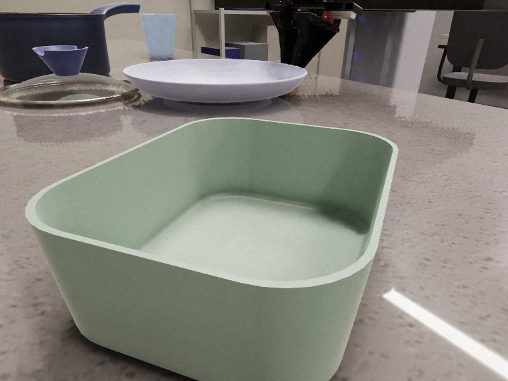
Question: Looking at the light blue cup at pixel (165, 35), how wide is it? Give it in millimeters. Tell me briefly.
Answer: Approximately 66 mm.

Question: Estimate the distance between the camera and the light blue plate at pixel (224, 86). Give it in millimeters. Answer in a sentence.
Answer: It's 377 mm away.

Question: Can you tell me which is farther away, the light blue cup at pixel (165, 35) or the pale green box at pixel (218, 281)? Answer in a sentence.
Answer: My answer is the light blue cup.

